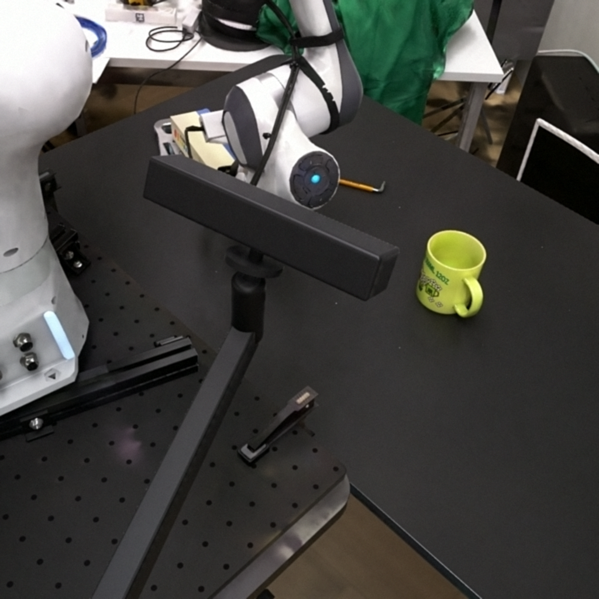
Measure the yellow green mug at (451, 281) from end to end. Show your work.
Physical span ≈ 12.5 cm
Edges: (445, 314), (461, 231)
Span in pixels = sqrt((461 - 445)^2 + (314 - 231)^2) = 85 px
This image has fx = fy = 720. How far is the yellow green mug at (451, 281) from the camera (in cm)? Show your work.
Depth = focal length * physical span / span in pixels = 720 * 12.5 / 85 = 105.9 cm
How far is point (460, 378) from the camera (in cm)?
100.6
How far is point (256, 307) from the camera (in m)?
0.485
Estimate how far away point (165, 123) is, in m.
1.342
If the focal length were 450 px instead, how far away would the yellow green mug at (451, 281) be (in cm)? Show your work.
Depth = focal length * physical span / span in pixels = 450 * 12.5 / 85 = 66.2 cm
